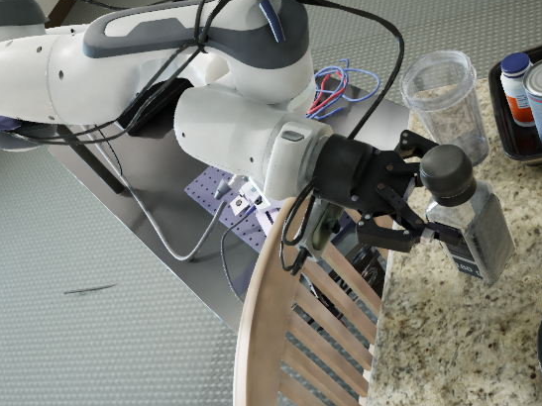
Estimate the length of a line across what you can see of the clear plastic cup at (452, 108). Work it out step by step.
Real span ≈ 17.6 cm
Edge pixels: (423, 55), (481, 162)
Apparent span = √((481 − 423)² + (162 − 55)²) = 122 px
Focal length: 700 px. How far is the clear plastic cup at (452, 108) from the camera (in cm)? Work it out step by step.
Distance = focal length × real span / apparent span = 700 × 17.6 / 122 = 101.0 cm
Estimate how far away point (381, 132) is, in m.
1.502
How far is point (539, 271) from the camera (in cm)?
85.6
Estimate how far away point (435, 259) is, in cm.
93.2
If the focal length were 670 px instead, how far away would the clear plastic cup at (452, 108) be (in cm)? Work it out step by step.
Distance = focal length × real span / apparent span = 670 × 17.6 / 122 = 96.7 cm
